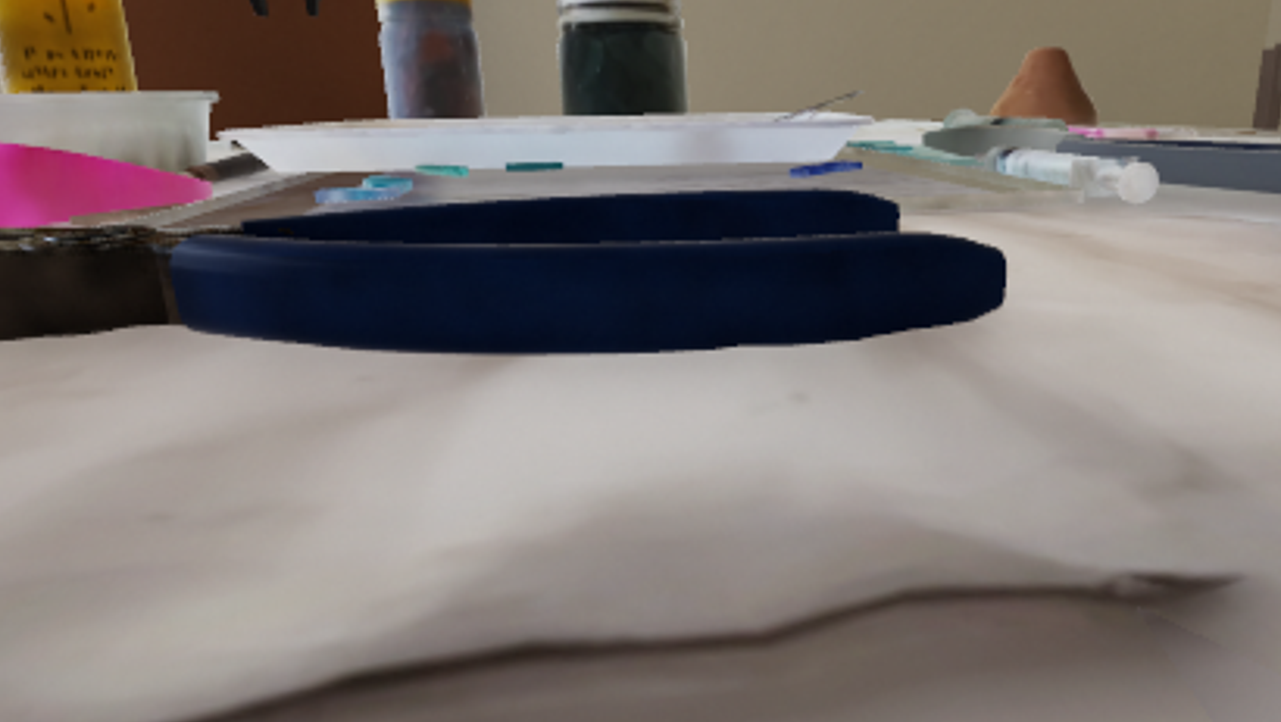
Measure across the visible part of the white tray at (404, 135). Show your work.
Physical size ≈ 25.0 cm
Edges: (246, 147), (852, 136)
Apparent size = sqrt((852 - 246)^2 + (147 - 136)^2) = 606 px
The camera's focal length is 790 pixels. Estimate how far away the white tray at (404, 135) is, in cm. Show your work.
Depth = focal length * physical size / apparent size = 790 * 25.0 / 606 = 32.6 cm
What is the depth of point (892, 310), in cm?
10.8
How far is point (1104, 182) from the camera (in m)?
0.23
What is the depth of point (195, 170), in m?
0.33
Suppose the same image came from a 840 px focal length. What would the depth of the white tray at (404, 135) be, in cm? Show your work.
Depth = focal length * physical size / apparent size = 840 * 25.0 / 606 = 34.7 cm
